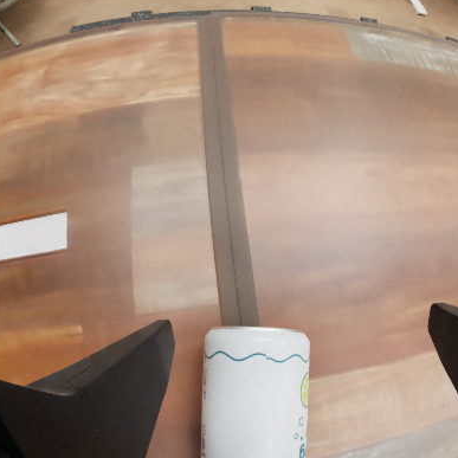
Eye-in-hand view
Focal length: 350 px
How should I move, left or right, to get my gripper in line with the spot at (39, 244)? Left.
Is the spot at (39, 244) still farther away than 50 mm along the line the tool tip is pointing? (Y/N) Y.
